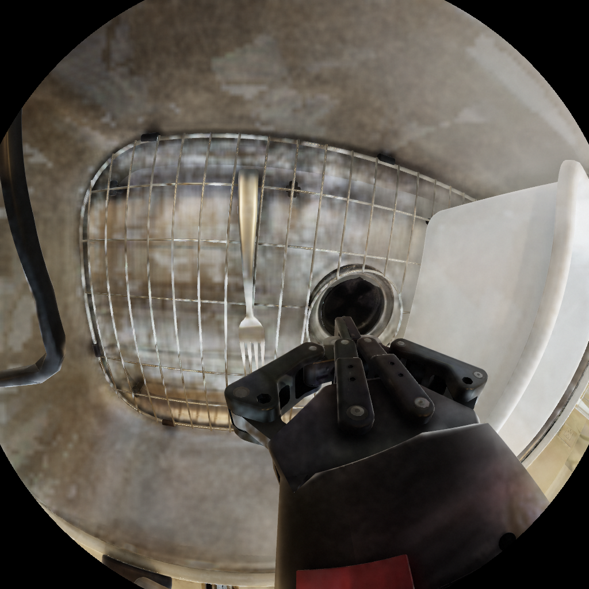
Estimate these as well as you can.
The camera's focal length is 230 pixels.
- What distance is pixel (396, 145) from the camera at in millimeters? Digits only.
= 166
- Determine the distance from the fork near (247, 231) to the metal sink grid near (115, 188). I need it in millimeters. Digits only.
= 151
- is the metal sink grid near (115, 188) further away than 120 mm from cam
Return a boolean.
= true
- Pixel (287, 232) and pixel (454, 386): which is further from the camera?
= pixel (287, 232)
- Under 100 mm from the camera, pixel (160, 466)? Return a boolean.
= false
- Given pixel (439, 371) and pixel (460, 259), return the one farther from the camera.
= pixel (460, 259)
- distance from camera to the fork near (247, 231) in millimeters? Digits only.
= 186
